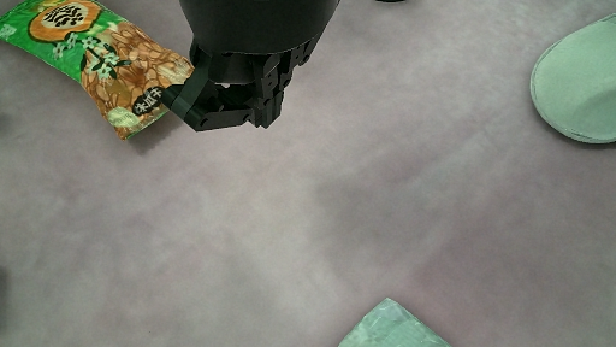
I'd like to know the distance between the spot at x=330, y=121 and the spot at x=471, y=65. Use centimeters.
15.2 centimeters.
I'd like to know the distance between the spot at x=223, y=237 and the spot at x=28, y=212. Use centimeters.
14.9 centimeters.
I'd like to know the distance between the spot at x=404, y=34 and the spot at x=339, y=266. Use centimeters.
25.5 centimeters.
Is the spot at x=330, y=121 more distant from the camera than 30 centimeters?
Yes.
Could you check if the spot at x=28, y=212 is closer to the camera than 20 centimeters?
No.
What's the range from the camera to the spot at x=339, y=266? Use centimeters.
43.1 centimeters.
